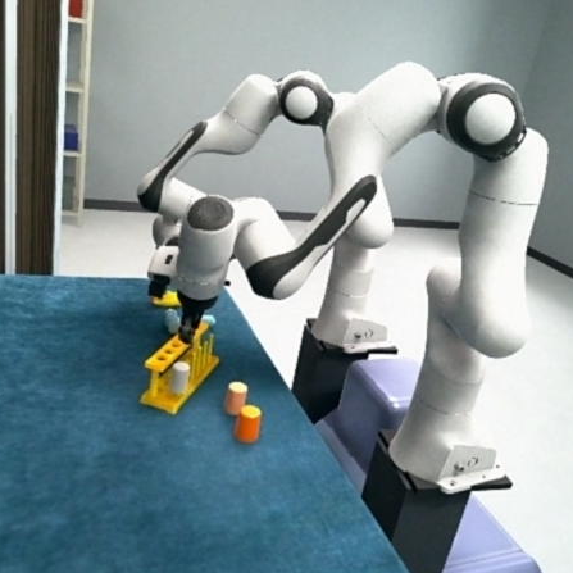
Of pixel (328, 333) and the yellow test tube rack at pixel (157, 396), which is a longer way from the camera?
pixel (328, 333)
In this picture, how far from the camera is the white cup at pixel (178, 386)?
roughly 1156 mm
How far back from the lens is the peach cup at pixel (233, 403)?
roughly 1174 mm
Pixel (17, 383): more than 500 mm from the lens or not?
yes
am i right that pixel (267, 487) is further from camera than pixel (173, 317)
no
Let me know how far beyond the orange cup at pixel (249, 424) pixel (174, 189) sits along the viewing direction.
roughly 315 mm
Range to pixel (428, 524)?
roughly 1132 mm
